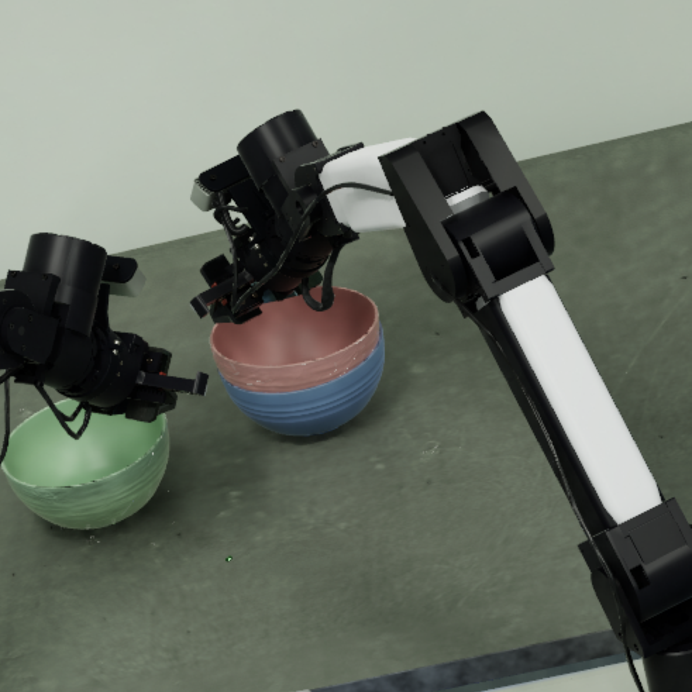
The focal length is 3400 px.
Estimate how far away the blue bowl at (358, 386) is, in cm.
287.9
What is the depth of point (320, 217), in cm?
269.7
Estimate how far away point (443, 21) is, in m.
3.185
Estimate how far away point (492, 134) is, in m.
2.472
